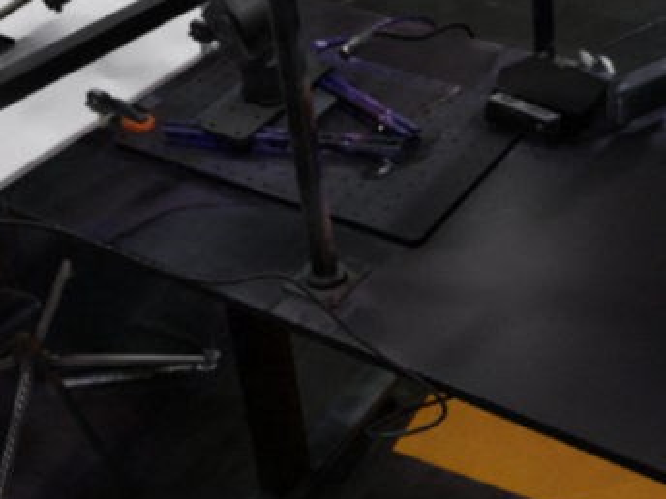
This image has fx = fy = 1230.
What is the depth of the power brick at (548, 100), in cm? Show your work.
Physical span ~ 13.2 cm
Endpoints: (495, 78), (594, 120)
Span in pixels = sqrt((594 - 495)**2 + (120 - 78)**2) = 108 px
Distance from the camera = focal length * physical span / span in pixels = 1230 * 13.2 / 108 = 150.3 cm
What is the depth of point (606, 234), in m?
1.360
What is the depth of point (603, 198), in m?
1.414
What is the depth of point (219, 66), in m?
1.681
